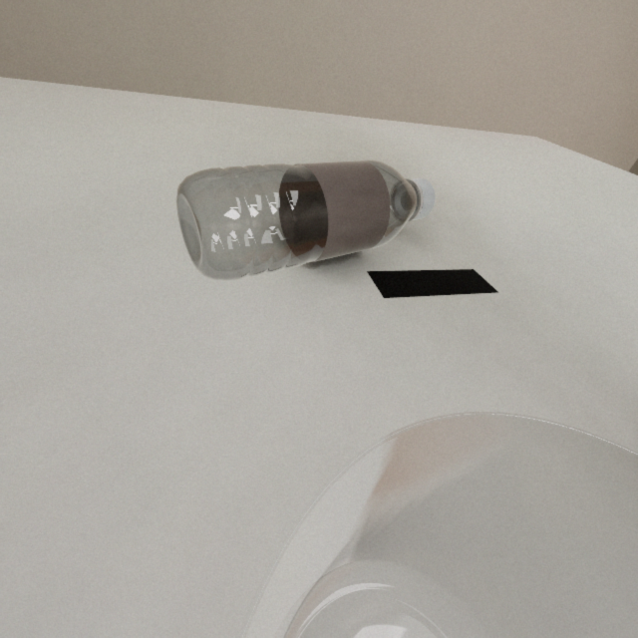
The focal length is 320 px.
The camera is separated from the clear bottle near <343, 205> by 17.7 centimetres.
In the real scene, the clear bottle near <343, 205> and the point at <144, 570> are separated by 17.0 centimetres, point to point.
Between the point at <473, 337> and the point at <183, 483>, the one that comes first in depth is the point at <183, 483>.
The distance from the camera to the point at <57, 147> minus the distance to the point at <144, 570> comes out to 22.1 centimetres.
